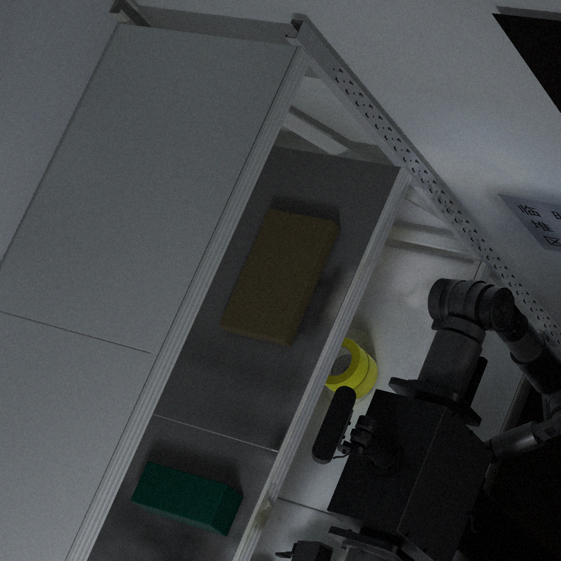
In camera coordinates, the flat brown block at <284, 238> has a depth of 4.51 meters.
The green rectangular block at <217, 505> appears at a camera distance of 4.23 meters.
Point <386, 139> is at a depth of 4.41 meters.
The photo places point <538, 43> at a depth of 3.75 meters.
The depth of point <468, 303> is 4.13 meters.
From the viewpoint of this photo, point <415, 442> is 3.98 meters away.
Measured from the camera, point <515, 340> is 4.17 meters away.
